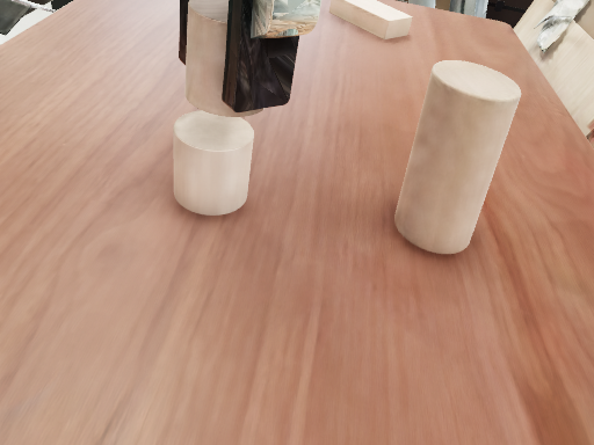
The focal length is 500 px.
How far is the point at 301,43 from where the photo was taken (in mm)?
343

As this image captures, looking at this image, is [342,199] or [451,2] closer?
[342,199]

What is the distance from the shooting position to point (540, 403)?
0.486 feet

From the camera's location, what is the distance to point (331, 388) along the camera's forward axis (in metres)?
0.141

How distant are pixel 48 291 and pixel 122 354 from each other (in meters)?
0.033

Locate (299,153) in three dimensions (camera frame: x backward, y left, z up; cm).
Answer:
(-23.4, -0.1, 3.2)

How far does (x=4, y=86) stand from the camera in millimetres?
240

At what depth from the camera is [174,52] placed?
299mm

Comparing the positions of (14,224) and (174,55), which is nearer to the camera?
(14,224)

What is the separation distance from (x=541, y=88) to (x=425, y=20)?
0.130m

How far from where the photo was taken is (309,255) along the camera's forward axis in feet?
0.597

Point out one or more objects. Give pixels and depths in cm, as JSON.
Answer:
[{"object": "tall wooden cylinder", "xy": [451, 196], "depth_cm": 18.0}, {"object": "wooden block", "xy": [355, 14], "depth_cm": 38.4}, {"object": "crumpled silver tape", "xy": [549, 34], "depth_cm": 42.9}, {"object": "small cylinder", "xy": [203, 180], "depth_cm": 17.9}]

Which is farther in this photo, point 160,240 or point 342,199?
point 342,199

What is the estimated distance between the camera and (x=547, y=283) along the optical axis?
190 mm

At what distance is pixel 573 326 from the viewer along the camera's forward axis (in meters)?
0.175

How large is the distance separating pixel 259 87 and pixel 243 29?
1.9 cm

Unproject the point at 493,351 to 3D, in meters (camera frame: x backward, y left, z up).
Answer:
(-0.161, -0.063, -0.041)

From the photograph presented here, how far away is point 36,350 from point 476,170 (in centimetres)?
14.9
